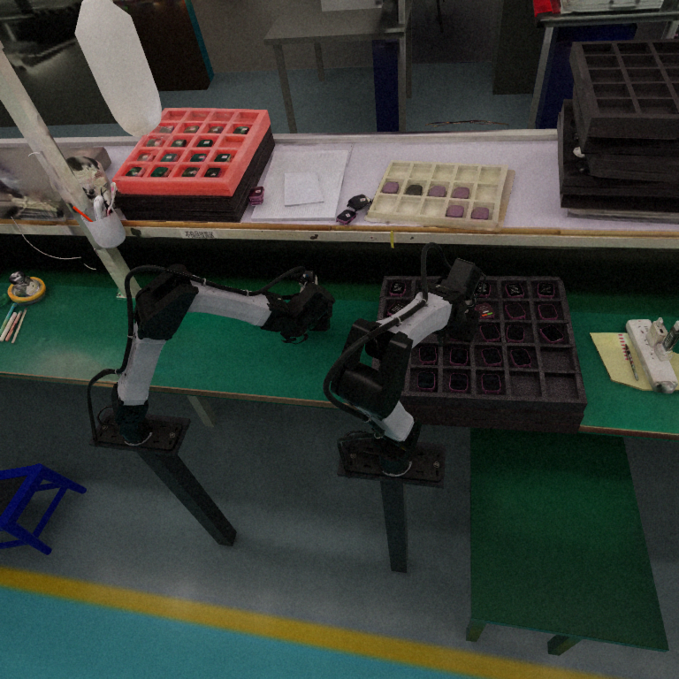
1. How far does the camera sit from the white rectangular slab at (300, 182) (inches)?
52.3 in.
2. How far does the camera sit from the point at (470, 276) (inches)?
37.8 in.
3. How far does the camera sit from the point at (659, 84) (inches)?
39.6 in.
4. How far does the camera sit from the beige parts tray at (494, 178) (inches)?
49.6 in.
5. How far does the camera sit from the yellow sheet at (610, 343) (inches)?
47.6 in.
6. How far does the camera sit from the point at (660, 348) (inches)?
44.5 in.
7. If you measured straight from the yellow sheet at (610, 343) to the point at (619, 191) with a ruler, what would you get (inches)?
14.2 in.
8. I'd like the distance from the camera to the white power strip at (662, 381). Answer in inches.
43.1 in.
